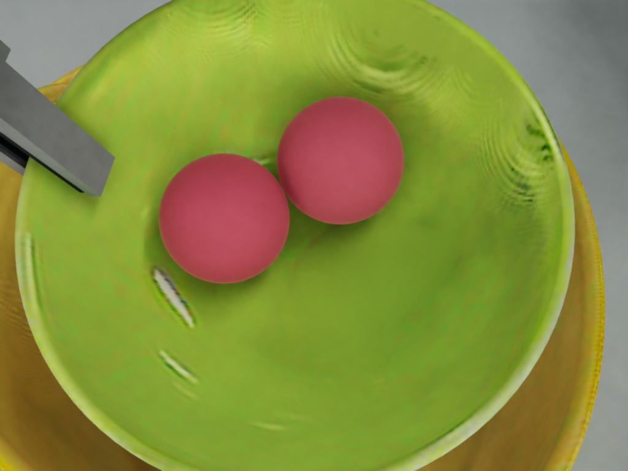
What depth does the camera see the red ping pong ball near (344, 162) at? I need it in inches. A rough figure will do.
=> 9
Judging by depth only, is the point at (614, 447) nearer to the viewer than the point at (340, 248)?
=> No
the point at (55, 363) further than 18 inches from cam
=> No
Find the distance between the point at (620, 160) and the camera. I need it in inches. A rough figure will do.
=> 14
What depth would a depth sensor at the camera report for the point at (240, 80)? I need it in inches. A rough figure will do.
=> 10
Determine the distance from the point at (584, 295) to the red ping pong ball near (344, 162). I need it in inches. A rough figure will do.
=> 3
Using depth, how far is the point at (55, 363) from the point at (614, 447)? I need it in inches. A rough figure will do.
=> 9
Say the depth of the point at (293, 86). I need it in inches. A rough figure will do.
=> 10
